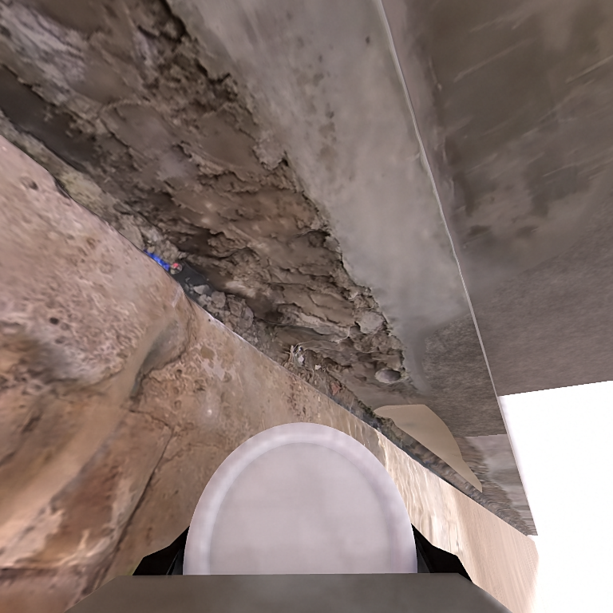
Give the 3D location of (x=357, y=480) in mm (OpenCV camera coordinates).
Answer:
(21, 72, 121)

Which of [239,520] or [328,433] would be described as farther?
[328,433]

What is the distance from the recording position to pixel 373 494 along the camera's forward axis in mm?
117

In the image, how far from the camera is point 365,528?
109 mm

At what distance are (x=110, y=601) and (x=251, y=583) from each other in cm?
1.1

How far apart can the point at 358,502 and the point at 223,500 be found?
0.054 m

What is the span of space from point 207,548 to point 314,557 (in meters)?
0.039

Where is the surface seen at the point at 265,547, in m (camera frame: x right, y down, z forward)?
(-0.015, 0.087, 0.106)

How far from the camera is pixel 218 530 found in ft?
0.358

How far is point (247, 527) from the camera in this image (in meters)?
0.110

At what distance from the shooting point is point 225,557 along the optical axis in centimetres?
10.4

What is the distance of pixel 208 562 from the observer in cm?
10.3

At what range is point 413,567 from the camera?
0.328ft

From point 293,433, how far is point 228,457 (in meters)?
0.029

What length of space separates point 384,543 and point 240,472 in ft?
0.200

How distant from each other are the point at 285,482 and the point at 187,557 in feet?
0.133

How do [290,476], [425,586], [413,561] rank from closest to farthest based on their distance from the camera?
[425,586] → [413,561] → [290,476]

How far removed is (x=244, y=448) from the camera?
5.04 inches

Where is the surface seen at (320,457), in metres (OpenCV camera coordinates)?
(0.006, 0.066, 0.127)

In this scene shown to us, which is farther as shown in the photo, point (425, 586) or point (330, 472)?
point (330, 472)

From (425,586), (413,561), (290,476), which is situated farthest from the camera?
(290,476)

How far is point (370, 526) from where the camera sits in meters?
0.110

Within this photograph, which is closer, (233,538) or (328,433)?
(233,538)
